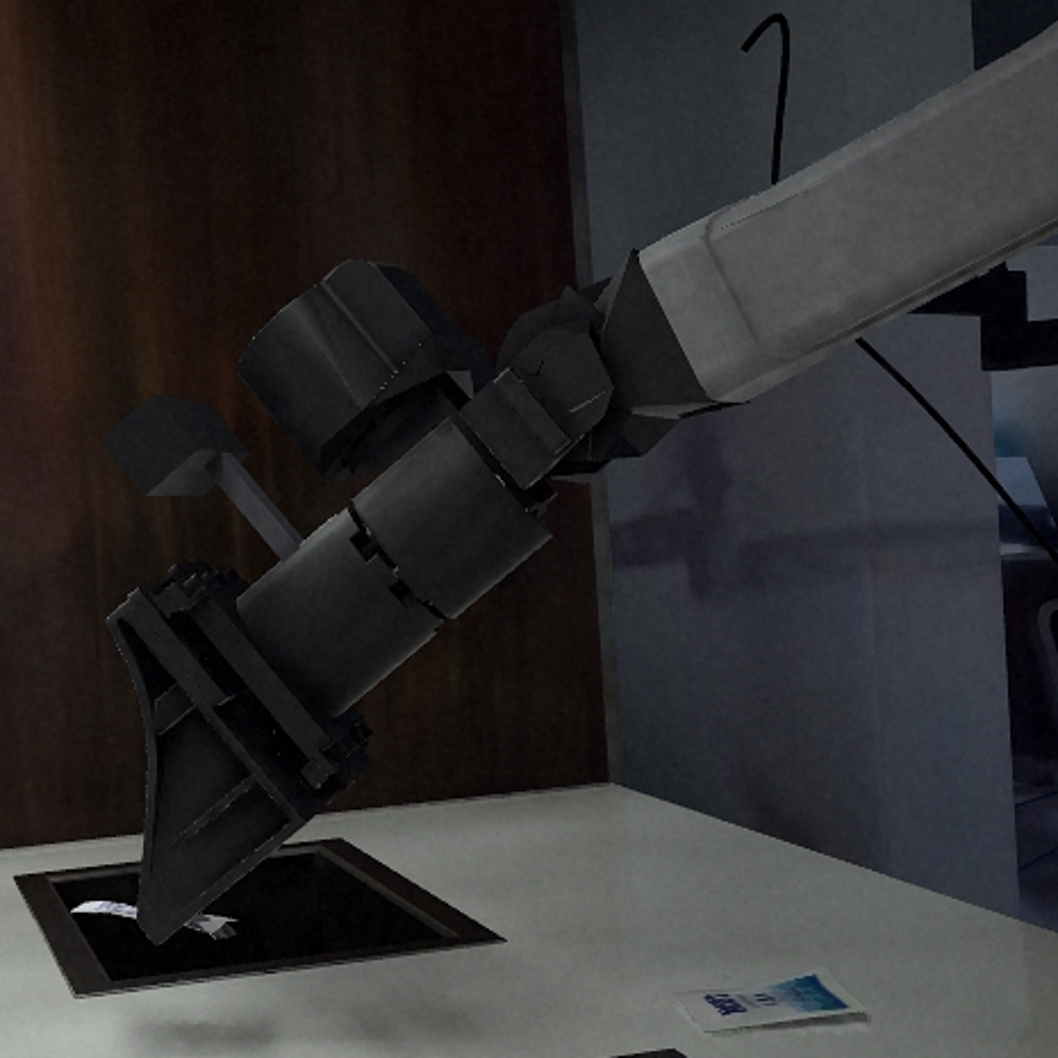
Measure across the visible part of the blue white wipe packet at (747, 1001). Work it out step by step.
Real size ≈ 5.9 cm
Endpoints: (684, 1010), (843, 988)
Size in pixels = √((843 − 684)² + (1010 − 988)²) = 161 px
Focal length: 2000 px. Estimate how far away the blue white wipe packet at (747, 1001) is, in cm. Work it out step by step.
Depth = focal length × real size / size in pixels = 2000 × 5.9 / 161 = 73.3 cm
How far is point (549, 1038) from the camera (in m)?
0.715
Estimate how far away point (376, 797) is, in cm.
123.8
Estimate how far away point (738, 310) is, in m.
0.648
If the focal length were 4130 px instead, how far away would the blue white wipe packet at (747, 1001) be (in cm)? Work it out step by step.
Depth = focal length × real size / size in pixels = 4130 × 5.9 / 161 = 151.3 cm
